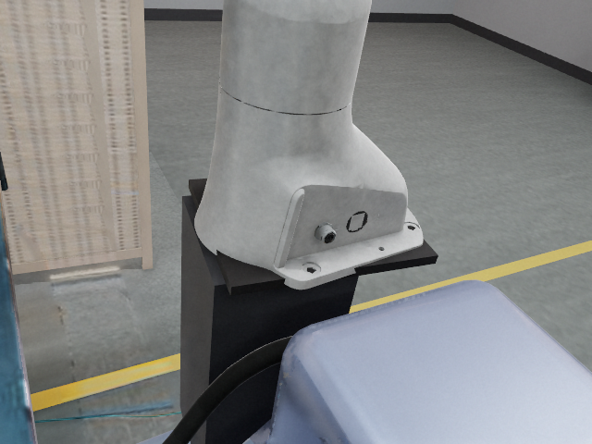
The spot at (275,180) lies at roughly 41 cm from the camera.
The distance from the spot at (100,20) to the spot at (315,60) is 92 cm.
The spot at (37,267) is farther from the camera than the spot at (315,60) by 103 cm.
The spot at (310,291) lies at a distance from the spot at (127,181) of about 100 cm.
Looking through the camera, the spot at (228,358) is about 49 cm away.
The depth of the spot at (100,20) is 111 cm.
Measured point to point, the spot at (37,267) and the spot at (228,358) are 110 cm apart.
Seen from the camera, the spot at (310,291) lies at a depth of 48 cm.
